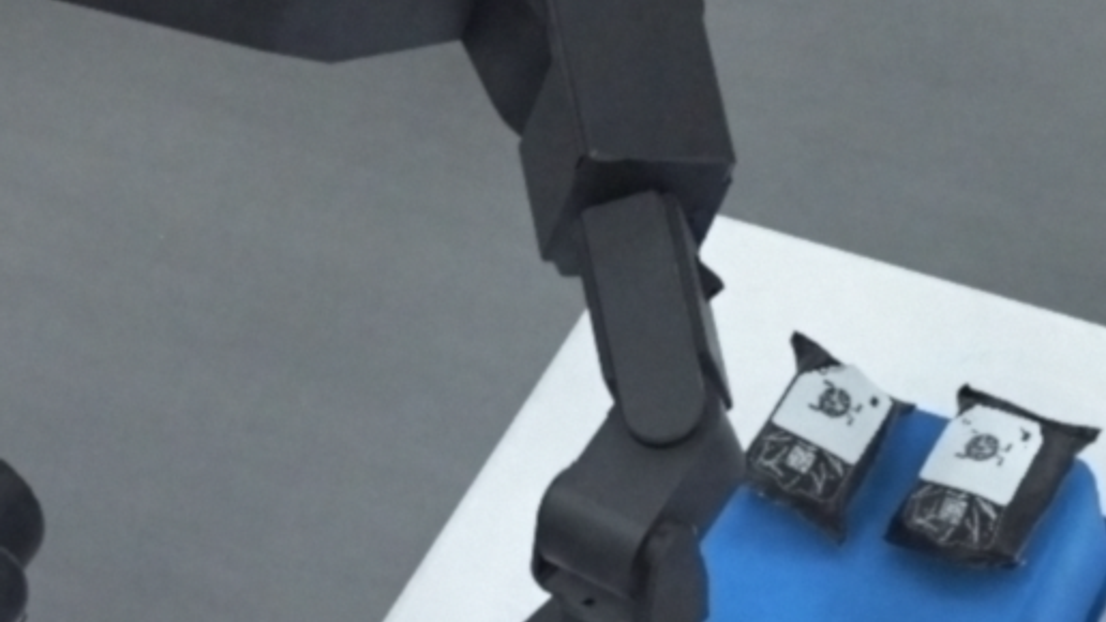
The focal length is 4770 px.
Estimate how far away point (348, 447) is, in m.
3.91
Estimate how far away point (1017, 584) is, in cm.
267.2
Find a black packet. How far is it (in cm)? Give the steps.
Location: (811, 468)
Edge pixels: (769, 412), (873, 467)
Apparent span = √((873 - 769)² + (467 - 412)²) = 118 px
True span ≈ 6.7 cm
Distance = focal length × true span / apparent span = 4770 × 6.7 / 118 = 270.8 cm
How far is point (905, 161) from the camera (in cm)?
417.9
